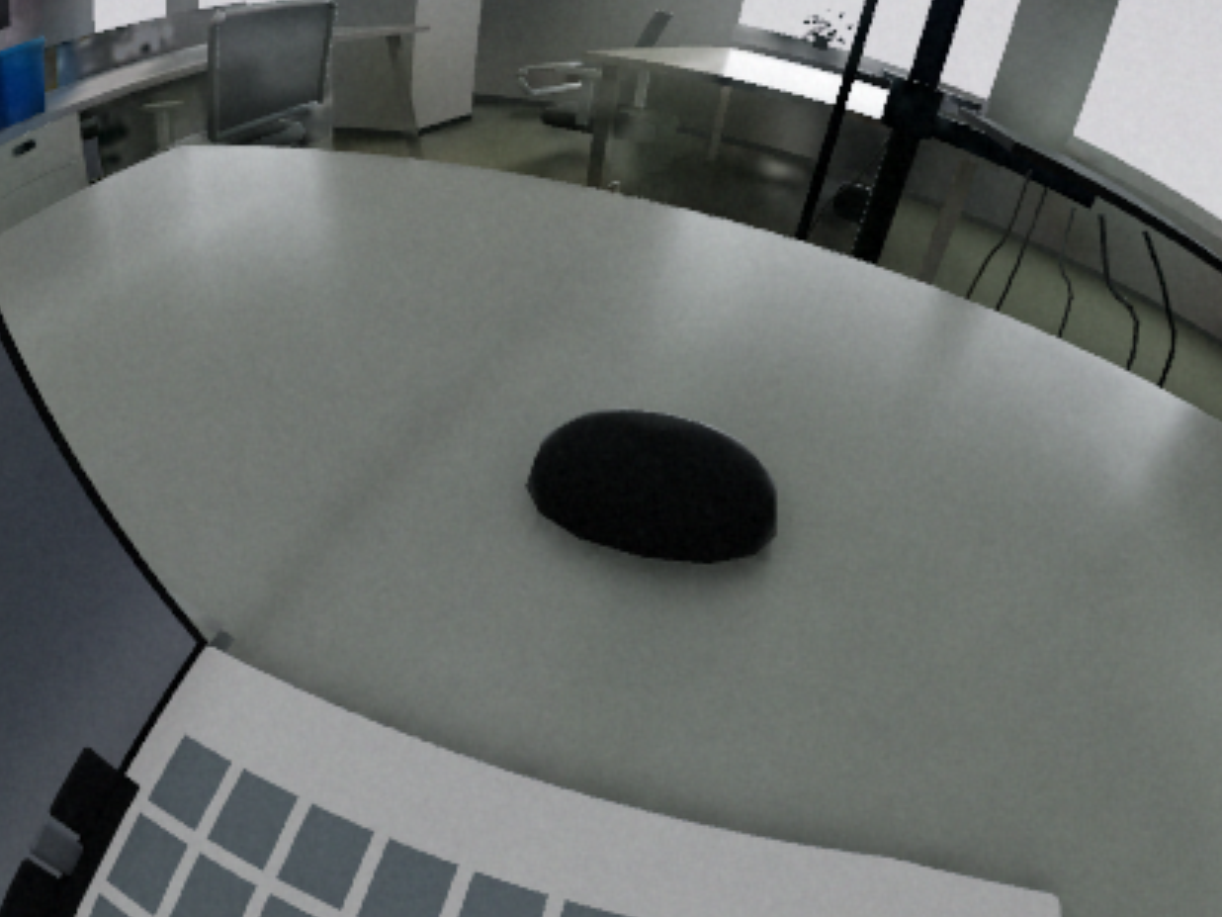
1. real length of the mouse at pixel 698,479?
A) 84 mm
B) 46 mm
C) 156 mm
A
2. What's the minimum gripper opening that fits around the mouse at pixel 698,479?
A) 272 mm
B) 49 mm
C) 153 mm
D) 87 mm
B
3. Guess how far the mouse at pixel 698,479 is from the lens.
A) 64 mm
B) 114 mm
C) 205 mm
C
